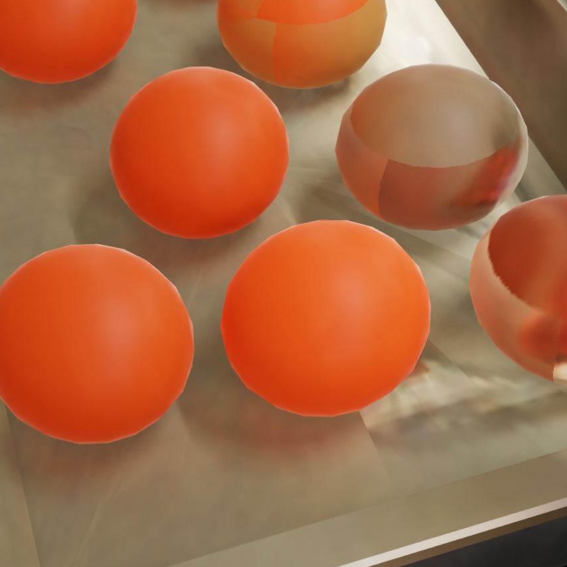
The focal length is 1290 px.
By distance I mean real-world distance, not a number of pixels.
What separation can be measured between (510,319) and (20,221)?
0.598 ft

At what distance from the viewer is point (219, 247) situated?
44.6cm

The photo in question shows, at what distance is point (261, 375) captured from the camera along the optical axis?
0.368m

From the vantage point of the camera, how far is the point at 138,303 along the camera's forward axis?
0.365 metres

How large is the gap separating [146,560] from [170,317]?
69 mm

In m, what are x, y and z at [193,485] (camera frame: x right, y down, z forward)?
(-0.027, 0.060, 0.380)

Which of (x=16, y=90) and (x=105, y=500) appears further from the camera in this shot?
(x=16, y=90)

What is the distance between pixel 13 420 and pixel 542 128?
221mm

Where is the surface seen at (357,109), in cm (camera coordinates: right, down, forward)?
(2.5, -5.8, 42.9)

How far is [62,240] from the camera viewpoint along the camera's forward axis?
450mm

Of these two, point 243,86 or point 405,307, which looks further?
point 243,86

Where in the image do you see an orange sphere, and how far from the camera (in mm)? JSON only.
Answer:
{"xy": [306, 341], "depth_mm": 360}

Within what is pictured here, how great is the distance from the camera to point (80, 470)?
385 mm

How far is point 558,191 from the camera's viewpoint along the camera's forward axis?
1.511ft

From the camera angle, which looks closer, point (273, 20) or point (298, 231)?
point (298, 231)

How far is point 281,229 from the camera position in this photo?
0.451 metres

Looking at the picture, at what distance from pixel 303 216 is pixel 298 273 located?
0.300 feet

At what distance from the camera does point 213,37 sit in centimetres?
52.8
